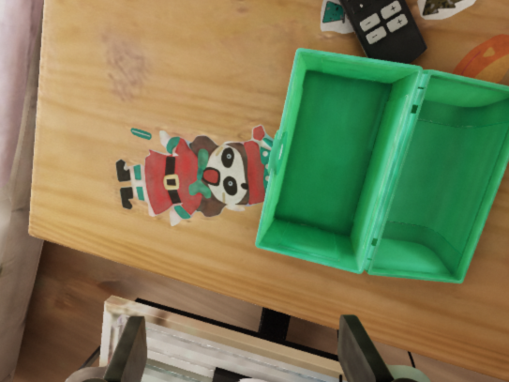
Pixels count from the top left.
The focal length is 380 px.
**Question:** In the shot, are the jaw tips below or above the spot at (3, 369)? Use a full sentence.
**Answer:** In the shot, the jaw tips are above the spot at (3, 369).

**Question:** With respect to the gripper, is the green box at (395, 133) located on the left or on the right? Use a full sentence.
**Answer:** The lateral correction needed for the green box is to the right.

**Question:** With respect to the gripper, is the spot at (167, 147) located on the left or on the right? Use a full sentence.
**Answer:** The lateral correction needed for the spot at (167, 147) is to the left.

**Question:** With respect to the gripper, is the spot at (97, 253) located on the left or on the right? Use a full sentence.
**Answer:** The lateral correction needed for the spot at (97, 253) is to the left.

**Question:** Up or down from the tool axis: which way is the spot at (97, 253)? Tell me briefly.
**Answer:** Move the gripper down.

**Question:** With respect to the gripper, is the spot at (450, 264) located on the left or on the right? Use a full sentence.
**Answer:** The lateral correction needed for the spot at (450, 264) is to the right.

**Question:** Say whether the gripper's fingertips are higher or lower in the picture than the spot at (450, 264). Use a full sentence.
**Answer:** The gripper's fingertips are lower in the picture.

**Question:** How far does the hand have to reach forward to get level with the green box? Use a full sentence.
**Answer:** Measured along the approach axis, the fingertips are short of the green box by 9.8 cm.

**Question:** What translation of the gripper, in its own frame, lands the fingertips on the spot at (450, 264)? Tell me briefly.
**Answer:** You'd move 16.3 cm right, 2.7 cm down and 11.2 cm forward.

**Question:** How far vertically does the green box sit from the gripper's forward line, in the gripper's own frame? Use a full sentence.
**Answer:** In the end effector frame, the vertical misalignment between the approach axis and the green box is 7.2 cm up.

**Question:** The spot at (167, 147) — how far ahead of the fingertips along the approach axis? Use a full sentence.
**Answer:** The approach depth from the fingertips to the spot at (167, 147) is about 19.1 cm.

